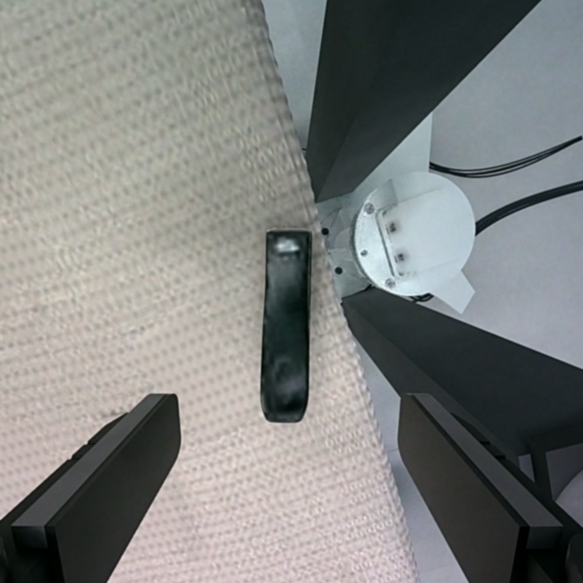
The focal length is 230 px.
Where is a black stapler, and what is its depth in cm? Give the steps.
Location: (294, 390)
Edge pixels: (283, 422), (287, 228)
Size in the image = √((287 - 283)² + (422 - 228)²) = 194 px
Real size ≈ 11.3 cm
Distance from the camera = focal length × real size / size in the image = 230 × 11.3 / 194 = 13.4 cm
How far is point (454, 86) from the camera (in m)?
0.310
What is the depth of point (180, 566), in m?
0.212
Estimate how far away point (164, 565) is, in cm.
21.2
